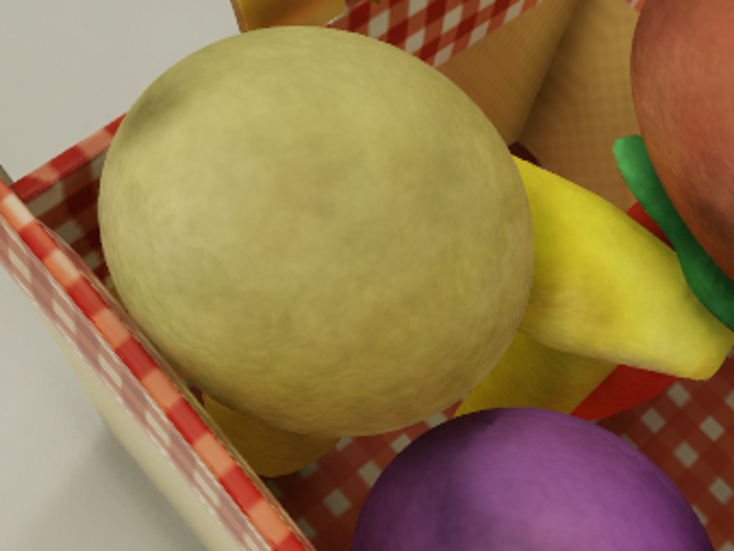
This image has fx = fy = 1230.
<question>Tell me if the pale yellow round toy at (385, 302) is wider than 10 cm.
A. Yes
B. No</question>
<answer>B</answer>
